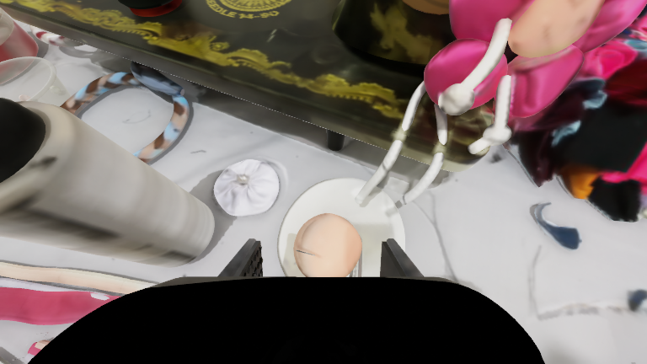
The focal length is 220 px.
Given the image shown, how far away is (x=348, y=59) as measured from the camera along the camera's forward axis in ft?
0.453

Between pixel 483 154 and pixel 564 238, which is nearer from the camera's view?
pixel 483 154

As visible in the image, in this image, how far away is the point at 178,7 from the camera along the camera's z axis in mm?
168

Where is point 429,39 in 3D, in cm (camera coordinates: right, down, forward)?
(6.0, -8.1, 12.7)

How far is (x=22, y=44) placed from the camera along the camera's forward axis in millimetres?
236

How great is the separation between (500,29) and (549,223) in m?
0.158

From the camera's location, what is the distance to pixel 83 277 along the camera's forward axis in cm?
14.6

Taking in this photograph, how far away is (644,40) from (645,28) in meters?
0.026

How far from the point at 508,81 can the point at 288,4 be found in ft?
0.519

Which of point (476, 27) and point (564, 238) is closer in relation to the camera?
point (476, 27)

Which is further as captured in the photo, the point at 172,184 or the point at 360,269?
the point at 360,269

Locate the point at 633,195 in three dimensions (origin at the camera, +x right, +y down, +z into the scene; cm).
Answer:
(22.5, 1.0, 16.3)

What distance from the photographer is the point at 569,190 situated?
0.177 m

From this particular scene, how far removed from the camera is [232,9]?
0.166m

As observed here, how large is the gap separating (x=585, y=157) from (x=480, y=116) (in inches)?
5.00

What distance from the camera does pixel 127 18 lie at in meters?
0.161

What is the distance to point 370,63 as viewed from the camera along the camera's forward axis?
0.136 metres

